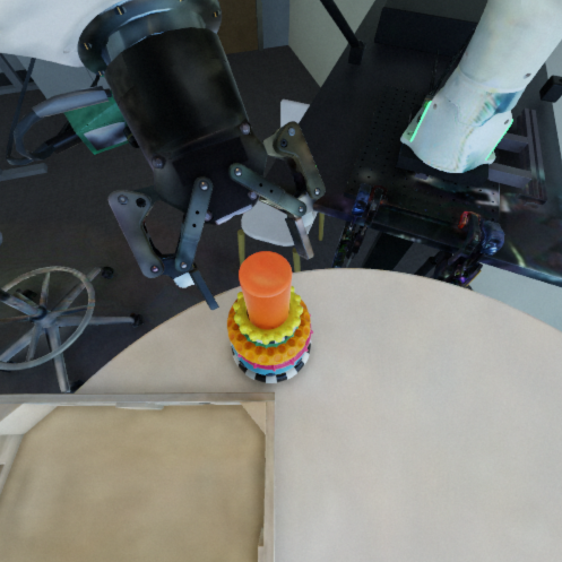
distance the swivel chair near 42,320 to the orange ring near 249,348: 142.6 centimetres.
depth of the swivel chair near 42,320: 121.1 centimetres.
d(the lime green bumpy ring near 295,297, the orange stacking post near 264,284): 7.2 centimetres.
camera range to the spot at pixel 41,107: 14.9 centimetres.
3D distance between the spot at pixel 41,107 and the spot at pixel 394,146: 66.2 centimetres.
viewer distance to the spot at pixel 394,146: 62.9 centimetres.
